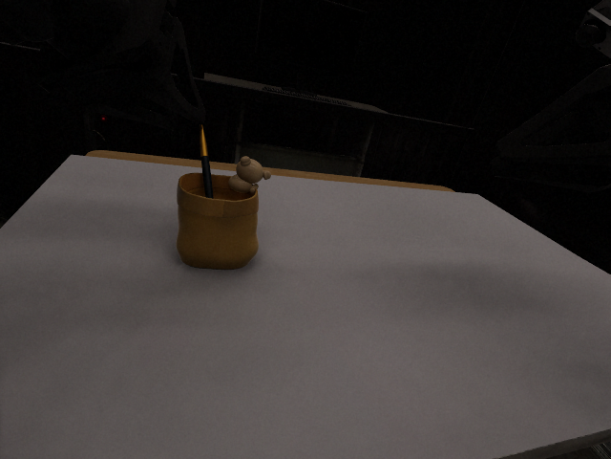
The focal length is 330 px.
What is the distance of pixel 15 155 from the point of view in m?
1.349

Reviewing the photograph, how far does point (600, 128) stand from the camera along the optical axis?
225mm

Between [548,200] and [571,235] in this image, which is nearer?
[571,235]

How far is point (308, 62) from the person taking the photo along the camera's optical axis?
5.692 feet

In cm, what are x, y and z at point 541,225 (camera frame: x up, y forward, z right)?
(2.0, 153.6, 109.1)

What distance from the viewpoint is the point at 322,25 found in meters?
1.664

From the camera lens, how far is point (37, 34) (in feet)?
0.623

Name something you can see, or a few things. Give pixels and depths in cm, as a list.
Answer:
- makeup brush [205, 175]: 33.4 cm
- mustard yellow holder [208, 229]: 30.6 cm

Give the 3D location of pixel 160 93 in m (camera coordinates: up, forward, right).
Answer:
(0.095, 0.233, -0.101)

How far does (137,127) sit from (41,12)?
2.095 metres

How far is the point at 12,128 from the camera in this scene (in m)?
1.302

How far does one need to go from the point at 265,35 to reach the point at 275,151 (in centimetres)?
57.6

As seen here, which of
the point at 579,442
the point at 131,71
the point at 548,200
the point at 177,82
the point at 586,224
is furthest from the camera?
the point at 548,200

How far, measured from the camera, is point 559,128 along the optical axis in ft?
0.911

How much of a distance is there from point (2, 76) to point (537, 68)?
7.412ft

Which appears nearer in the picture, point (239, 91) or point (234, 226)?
point (234, 226)

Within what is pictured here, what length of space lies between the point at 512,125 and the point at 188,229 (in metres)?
1.914

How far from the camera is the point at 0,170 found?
4.496 ft
